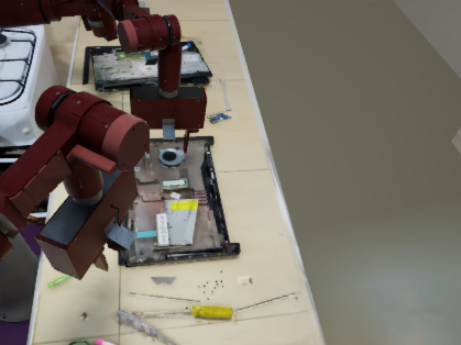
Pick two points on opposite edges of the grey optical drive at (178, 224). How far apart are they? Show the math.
Physical size: about 8.7 cm
Endpoints: (156, 224), (194, 224)
Size in pixels = 194 - 156 = 38 px
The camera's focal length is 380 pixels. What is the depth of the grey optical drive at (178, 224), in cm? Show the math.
Distance = focal length * physical size / size in pixels = 380 * 8.7 / 38 = 87.0 cm
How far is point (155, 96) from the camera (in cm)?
79.3
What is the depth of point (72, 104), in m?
0.355
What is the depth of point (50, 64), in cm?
161.3
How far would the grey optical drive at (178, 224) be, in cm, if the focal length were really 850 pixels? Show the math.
Distance = focal length * physical size / size in pixels = 850 * 8.7 / 38 = 194.6 cm
